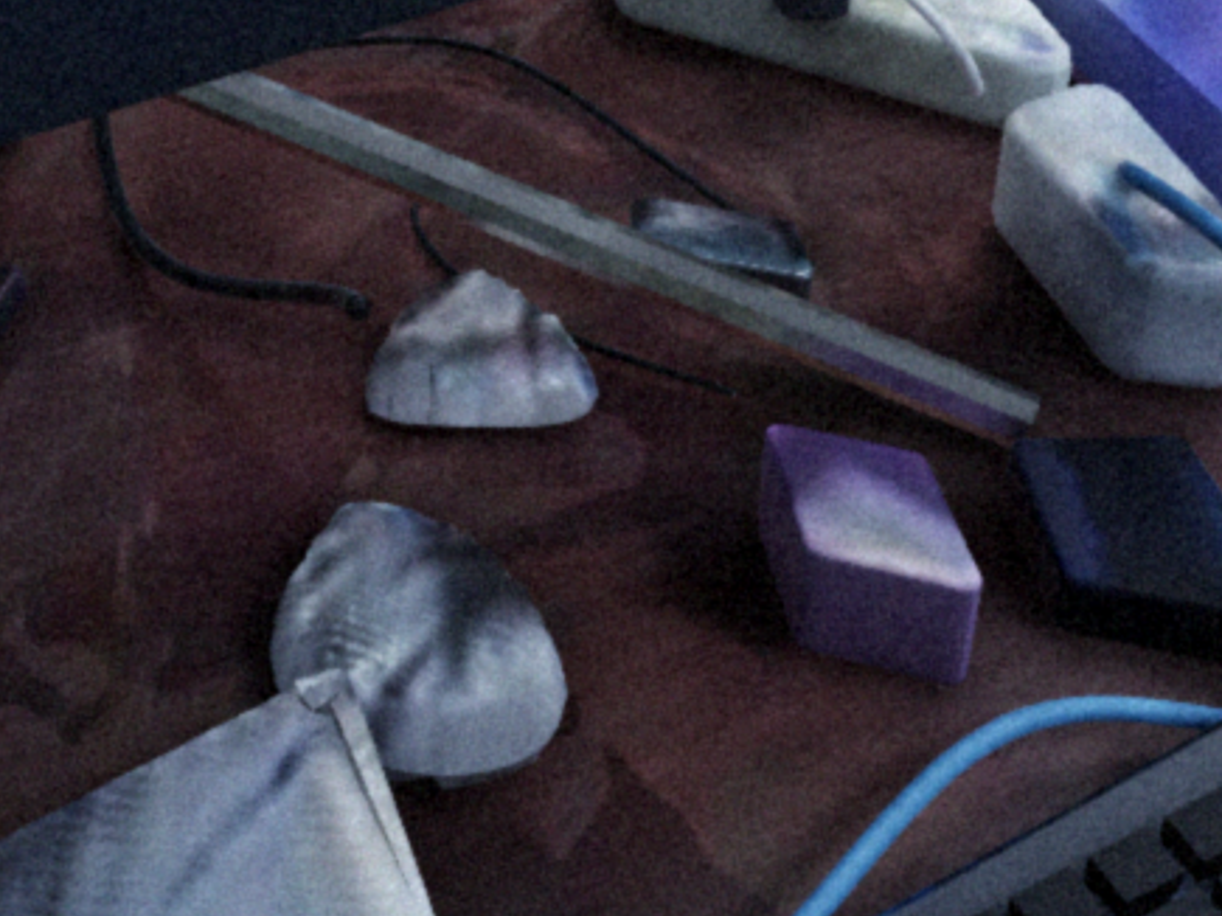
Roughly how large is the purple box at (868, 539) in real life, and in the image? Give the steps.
True size ≈ 5.2 cm
Edges: (843, 657), (888, 447)
Size in pixels = √((888 − 843)² + (657 − 447)²) = 215 px
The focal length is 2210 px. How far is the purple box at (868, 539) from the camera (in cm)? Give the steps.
Depth = focal length × true size ÷ size in pixels = 2210 × 5.2 ÷ 215 = 53.5 cm
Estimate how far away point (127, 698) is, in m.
0.538
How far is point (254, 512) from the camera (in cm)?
58.3
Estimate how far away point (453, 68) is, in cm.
73.2
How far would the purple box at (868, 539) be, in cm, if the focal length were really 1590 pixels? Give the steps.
Depth = focal length × true size ÷ size in pixels = 1590 × 5.2 ÷ 215 = 38.5 cm
